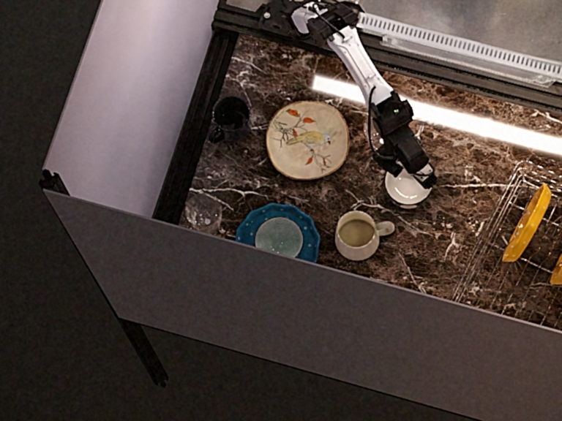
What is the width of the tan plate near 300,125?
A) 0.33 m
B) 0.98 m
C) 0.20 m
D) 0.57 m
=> C
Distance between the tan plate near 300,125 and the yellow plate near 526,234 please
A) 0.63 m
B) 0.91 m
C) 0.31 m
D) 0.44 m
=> A
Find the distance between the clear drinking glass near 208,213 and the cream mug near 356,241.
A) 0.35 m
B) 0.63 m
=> A
